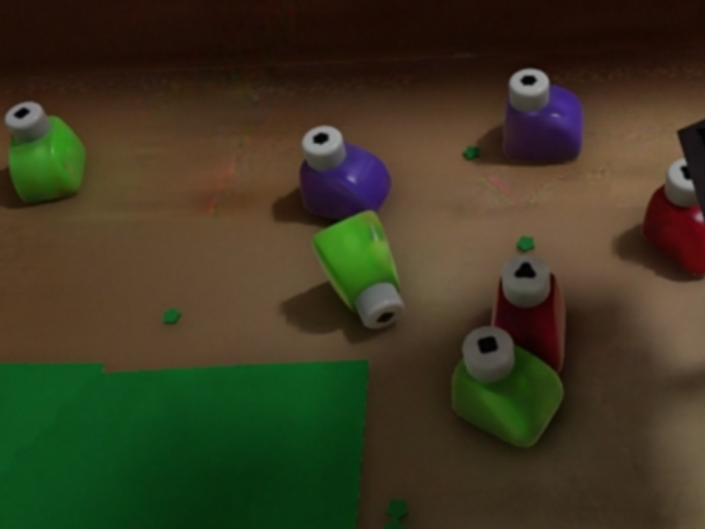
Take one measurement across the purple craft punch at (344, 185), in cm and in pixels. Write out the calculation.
Actual size ≈ 3.5 cm
Endpoints: (305, 159), (380, 209)
Apparent size = sqrt((380 - 305)^2 + (209 - 159)^2) = 90 px
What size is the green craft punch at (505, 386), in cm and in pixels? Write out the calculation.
Actual size ≈ 3.4 cm
Endpoints: (460, 361), (554, 413)
Apparent size = sqrt((554 - 460)^2 + (413 - 361)^2) = 107 px
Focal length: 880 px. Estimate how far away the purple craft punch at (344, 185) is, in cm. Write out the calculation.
Depth = focal length * actual size / apparent size = 880 * 3.5 / 90 = 34.2 cm
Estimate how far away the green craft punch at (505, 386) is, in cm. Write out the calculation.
Depth = focal length * actual size / apparent size = 880 * 3.4 / 107 = 28.0 cm
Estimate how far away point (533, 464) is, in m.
0.277
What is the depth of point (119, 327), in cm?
32.8
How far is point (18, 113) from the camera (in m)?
0.360
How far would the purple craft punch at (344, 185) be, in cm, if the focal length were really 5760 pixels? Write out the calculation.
Depth = focal length * actual size / apparent size = 5760 * 3.5 / 90 = 224.0 cm
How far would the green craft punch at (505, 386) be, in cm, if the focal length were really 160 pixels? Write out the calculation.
Depth = focal length * actual size / apparent size = 160 * 3.4 / 107 = 5.1 cm
